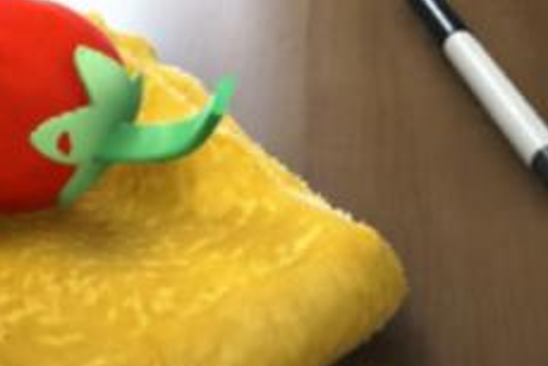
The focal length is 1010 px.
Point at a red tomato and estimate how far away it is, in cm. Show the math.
Position in the image: (32, 120)
Opposite edges: (56, 2), (56, 205)
Size in the image = 205 - 2 = 203 px
Physical size ≈ 4.3 cm
Depth = focal length × physical size / size in the image = 1010 × 4.3 / 203 = 21.4 cm
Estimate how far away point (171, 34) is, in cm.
36.3
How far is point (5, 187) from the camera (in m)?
0.201
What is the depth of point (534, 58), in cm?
33.2
